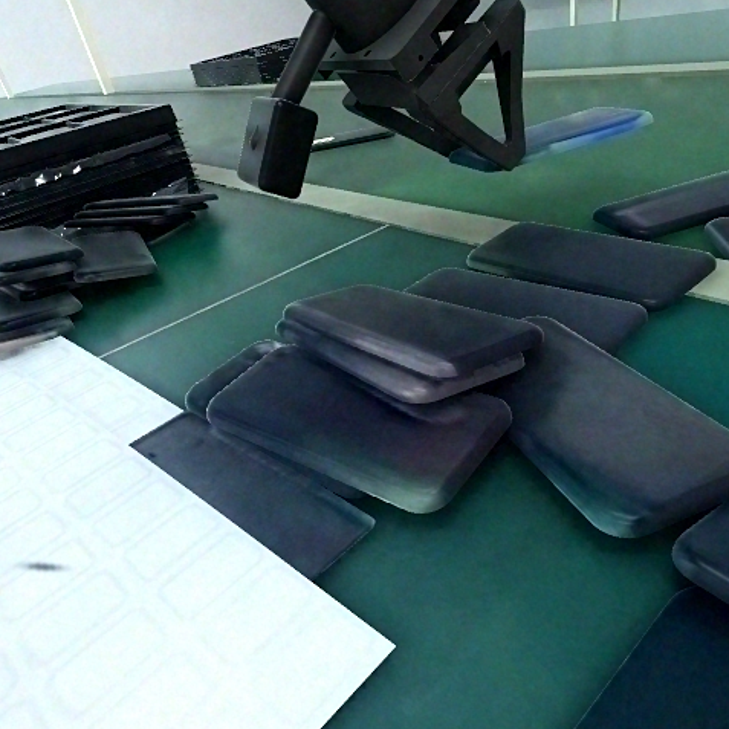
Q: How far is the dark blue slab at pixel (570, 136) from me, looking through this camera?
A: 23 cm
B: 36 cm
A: B
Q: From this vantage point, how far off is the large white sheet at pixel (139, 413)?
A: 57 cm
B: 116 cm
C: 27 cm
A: C
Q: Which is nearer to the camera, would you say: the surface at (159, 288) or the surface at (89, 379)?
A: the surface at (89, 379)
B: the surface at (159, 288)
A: A
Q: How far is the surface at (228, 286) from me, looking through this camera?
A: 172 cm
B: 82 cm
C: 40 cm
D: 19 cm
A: C
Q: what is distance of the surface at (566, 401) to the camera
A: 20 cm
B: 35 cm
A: A
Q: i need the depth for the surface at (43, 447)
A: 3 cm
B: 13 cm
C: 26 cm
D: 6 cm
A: C
